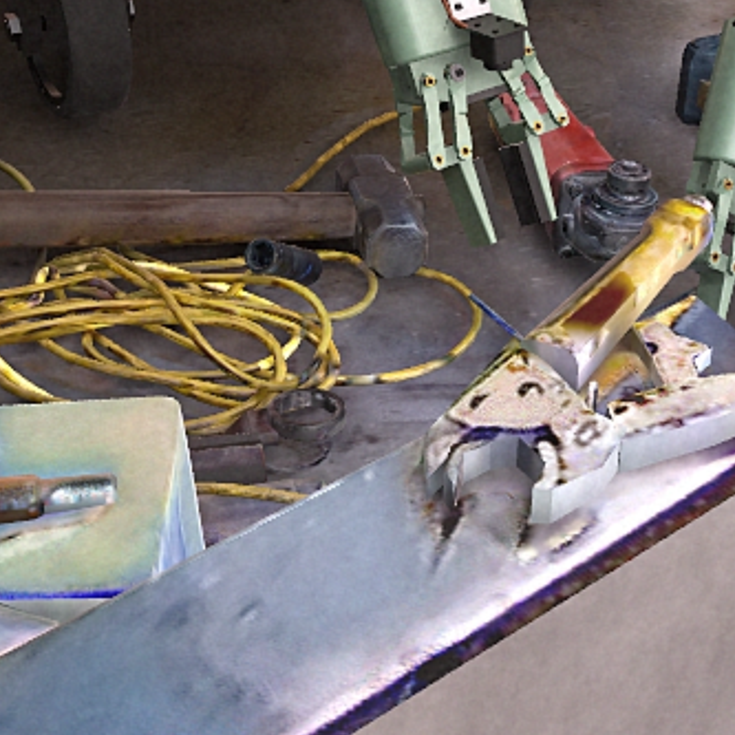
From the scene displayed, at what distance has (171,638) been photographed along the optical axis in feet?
1.702

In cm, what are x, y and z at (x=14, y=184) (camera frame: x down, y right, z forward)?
(-13.3, -25.3, 124.7)

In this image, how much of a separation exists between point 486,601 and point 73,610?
172mm

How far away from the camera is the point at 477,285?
1131mm

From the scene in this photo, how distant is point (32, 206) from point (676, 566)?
69.4 cm

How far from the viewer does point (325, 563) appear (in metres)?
0.545

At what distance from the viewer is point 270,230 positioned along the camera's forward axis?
1.136 metres

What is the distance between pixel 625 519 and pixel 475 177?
45.0cm

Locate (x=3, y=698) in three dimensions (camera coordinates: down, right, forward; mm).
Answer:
(92, -101, 501)

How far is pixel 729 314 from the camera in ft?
3.349

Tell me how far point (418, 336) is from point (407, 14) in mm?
222

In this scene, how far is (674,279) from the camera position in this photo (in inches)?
44.78

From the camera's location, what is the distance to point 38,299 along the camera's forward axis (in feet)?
3.603

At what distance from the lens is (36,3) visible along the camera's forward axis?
124.4cm
